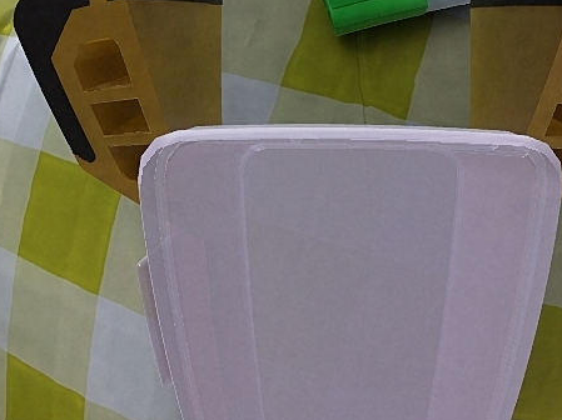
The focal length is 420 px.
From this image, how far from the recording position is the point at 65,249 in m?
0.179

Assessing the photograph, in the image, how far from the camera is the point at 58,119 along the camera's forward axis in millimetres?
77

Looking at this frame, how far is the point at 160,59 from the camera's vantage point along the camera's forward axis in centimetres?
7.3

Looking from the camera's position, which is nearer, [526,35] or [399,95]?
[526,35]

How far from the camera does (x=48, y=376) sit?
0.180 meters

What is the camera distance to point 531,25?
6.4cm

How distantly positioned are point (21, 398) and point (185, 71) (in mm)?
205

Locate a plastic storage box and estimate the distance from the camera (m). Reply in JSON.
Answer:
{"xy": [302, 339], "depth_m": 0.069}

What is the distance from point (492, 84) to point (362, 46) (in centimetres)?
8.6

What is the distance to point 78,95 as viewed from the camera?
72 millimetres

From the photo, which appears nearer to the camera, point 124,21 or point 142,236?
point 124,21

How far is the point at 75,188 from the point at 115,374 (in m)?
0.087

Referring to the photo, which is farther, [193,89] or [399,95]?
[399,95]

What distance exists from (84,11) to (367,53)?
126 mm

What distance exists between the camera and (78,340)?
0.581ft

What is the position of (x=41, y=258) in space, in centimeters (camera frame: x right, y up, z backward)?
(-11.8, -2.3, -18.2)

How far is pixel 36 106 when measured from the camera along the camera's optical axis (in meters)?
0.185

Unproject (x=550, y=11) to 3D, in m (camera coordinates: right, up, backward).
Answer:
(0.045, 0.035, -0.056)
